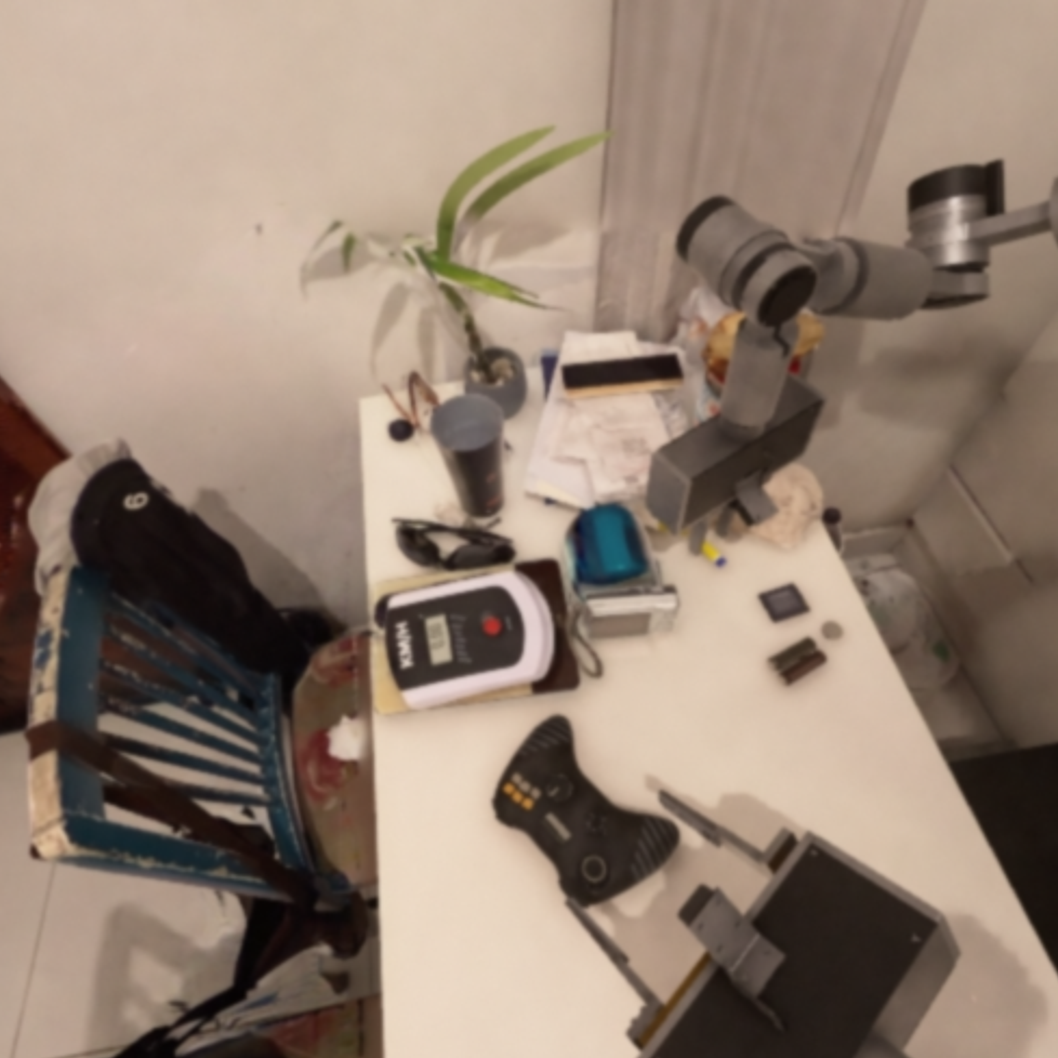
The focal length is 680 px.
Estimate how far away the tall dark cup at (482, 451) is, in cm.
71.2
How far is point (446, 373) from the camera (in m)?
0.956
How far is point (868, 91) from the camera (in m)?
0.571
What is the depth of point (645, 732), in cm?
63.9
